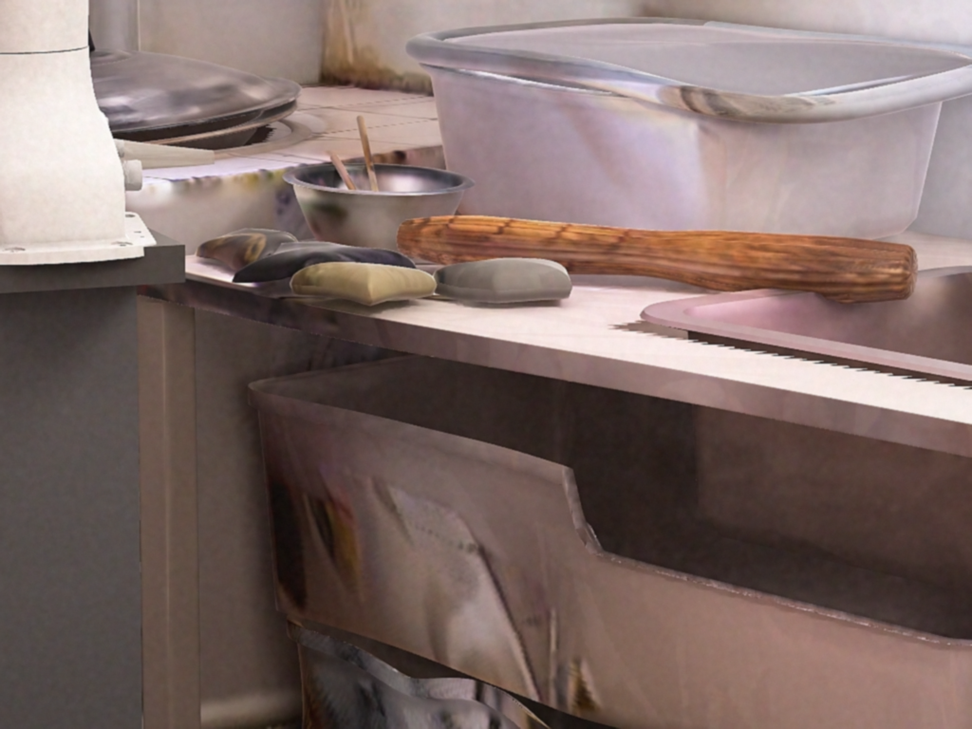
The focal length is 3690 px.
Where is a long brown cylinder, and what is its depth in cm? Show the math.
Position in the image: (724, 255)
Edges: (397, 229), (916, 276)
Apparent span = √((916 - 397)² + (276 - 229)²) = 521 px
True span ≈ 44.3 cm
Distance = focal length × true span / apparent span = 3690 × 44.3 / 521 = 313.8 cm
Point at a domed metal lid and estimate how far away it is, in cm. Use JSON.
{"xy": [164, 97], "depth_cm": 334.0}
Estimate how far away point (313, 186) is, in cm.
312.2
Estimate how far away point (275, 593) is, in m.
3.203
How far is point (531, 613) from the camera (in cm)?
296.6
